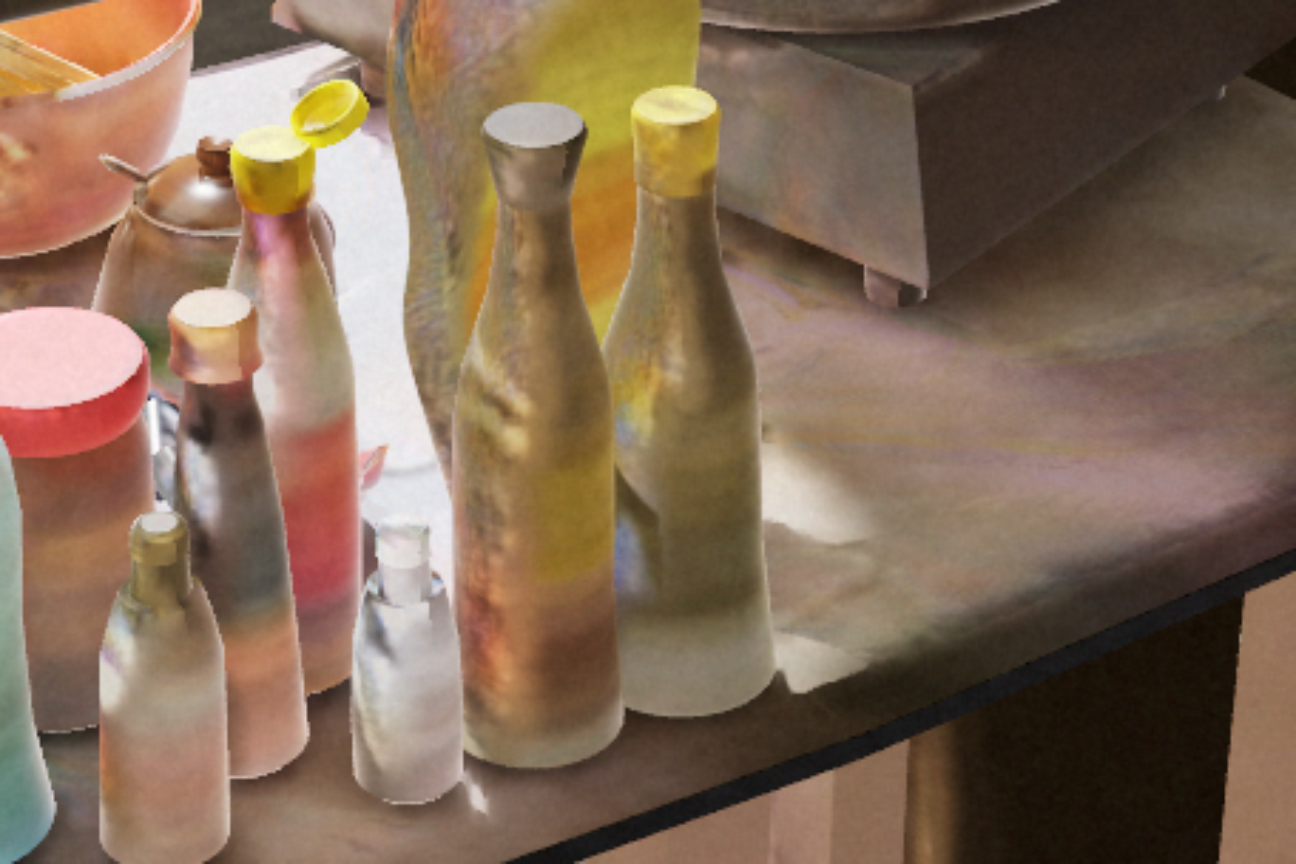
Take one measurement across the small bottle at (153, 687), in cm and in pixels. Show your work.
Real size ~ 4.6 cm
Endpoints: (100, 687), (224, 687)
Apparent size = 224 - 100 = 124 px
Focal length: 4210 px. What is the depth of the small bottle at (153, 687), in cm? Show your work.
Distance from the camera = focal length * real size / apparent size = 4210 * 4.6 / 124 = 156.2 cm
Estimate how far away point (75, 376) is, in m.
1.596
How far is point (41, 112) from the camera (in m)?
1.926
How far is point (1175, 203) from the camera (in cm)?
201.8
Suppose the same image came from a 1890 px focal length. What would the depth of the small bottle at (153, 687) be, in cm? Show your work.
Distance from the camera = focal length * real size / apparent size = 1890 * 4.6 / 124 = 70.1 cm
